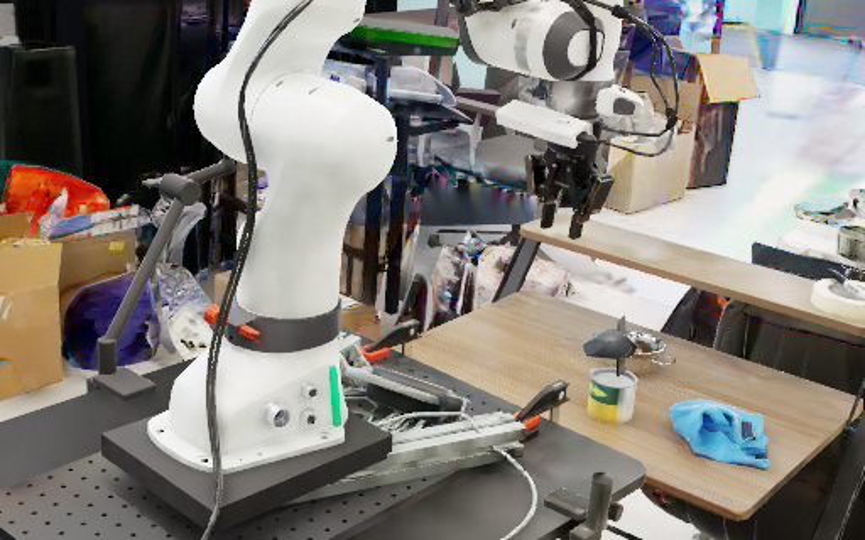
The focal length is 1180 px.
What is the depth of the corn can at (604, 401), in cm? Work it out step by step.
True span ≈ 6.3 cm
Opposite edges: (588, 400), (633, 405)
Apparent span = sqrt((633 - 588)^2 + (405 - 400)^2) = 45 px
Distance from the camera = focal length * true span / apparent span = 1180 * 6.3 / 45 = 165.2 cm
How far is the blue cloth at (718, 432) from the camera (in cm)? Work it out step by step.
True span ≈ 13.1 cm
Opposite edges: (670, 421), (766, 443)
Apparent span = sqrt((766 - 670)^2 + (443 - 421)^2) = 98 px
Distance from the camera = focal length * true span / apparent span = 1180 * 13.1 / 98 = 157.7 cm
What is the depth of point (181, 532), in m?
1.20
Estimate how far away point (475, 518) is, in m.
1.28
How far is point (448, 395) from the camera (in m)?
1.42
